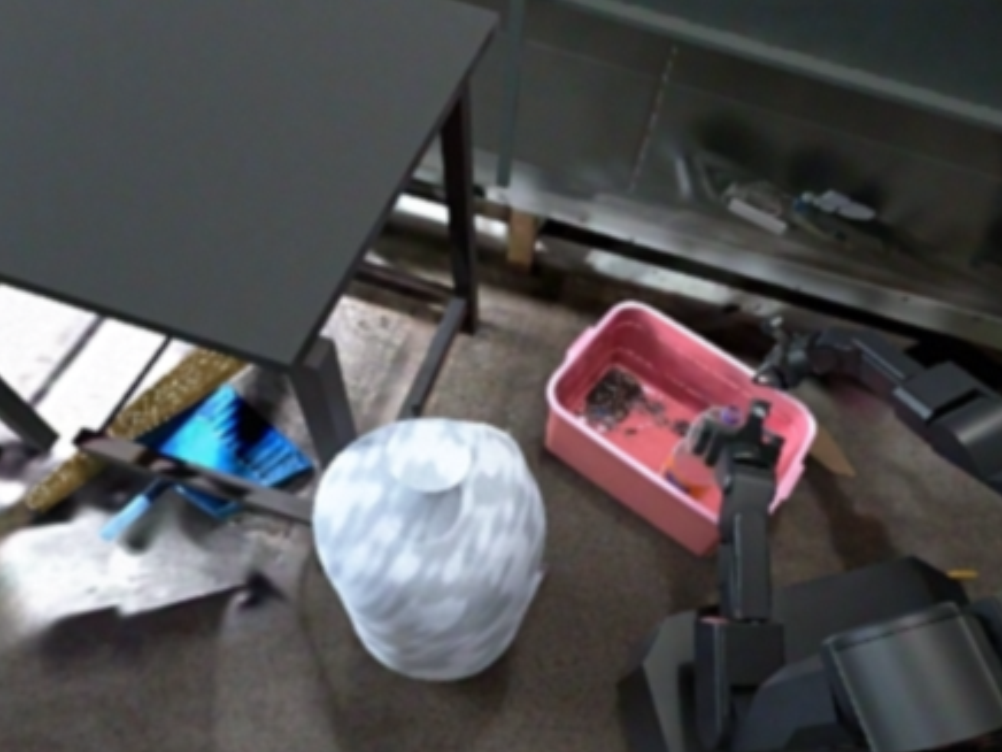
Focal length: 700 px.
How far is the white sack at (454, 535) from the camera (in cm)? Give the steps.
Actual size ~ 27.9 cm
Edges: (340, 593), (540, 493)
Apparent size = sqrt((540 - 340)**2 + (593 - 493)**2) = 224 px
Depth = focal length * actual size / apparent size = 700 * 27.9 / 224 = 87.2 cm
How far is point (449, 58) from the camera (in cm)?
101.1
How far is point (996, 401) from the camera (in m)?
1.055
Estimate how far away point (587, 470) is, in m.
1.491
